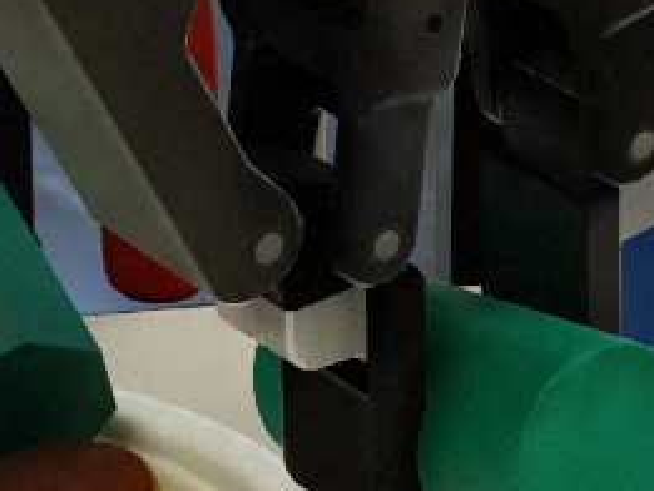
[request] Looking at this photo, what's the depth of the spot at [174, 21], in mm?
[reply] 407 mm
[request] Looking at this photo, what's the depth of the round green block located at [522, 419], in mm?
[reply] 445 mm
[request] Looking at this photo, what's the depth of the spot at [392, 194], in mm?
[reply] 439 mm
[request] Looking at this photo, what's the depth of the spot at [542, 101], in mm?
[reply] 470 mm
